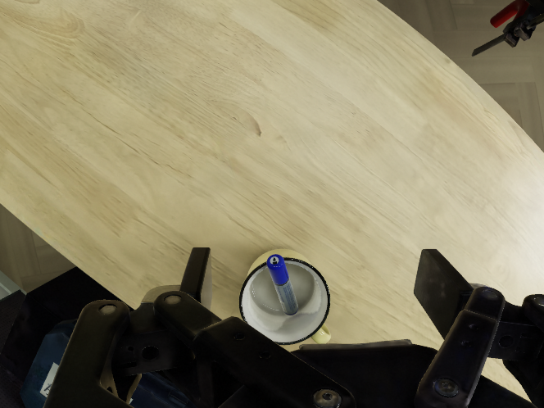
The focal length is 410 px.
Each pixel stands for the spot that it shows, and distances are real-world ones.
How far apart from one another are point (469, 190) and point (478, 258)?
0.09 m

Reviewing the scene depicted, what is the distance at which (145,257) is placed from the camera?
1.615ft

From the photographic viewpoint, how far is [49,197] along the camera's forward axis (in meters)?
0.48

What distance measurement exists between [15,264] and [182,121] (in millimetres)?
1072

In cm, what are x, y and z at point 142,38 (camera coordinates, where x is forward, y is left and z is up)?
(47.0, 16.1, 21.2)

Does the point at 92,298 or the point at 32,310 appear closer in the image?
the point at 32,310

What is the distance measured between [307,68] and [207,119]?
13.6 cm

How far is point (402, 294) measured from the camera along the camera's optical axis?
50.5cm

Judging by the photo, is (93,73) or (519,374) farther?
(93,73)

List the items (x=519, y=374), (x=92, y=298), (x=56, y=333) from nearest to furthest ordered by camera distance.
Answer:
1. (x=519, y=374)
2. (x=56, y=333)
3. (x=92, y=298)

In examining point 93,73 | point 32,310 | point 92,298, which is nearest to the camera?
point 93,73

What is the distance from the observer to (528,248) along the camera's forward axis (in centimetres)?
50.6

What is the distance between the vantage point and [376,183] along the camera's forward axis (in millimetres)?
493

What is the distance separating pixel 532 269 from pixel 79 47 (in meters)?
0.70

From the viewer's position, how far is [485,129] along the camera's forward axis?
0.49 meters

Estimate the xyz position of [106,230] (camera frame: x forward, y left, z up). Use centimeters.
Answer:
(48.8, 21.1, -3.2)

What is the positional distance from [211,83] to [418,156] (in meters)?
0.27

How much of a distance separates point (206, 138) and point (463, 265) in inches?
14.68

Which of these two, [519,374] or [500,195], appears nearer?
[519,374]

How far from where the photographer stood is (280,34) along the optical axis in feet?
1.56

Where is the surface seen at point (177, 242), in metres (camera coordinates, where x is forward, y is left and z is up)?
(0.492, 0.117, -0.048)

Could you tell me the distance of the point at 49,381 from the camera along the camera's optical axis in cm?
72.5

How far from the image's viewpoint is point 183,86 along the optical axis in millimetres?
477
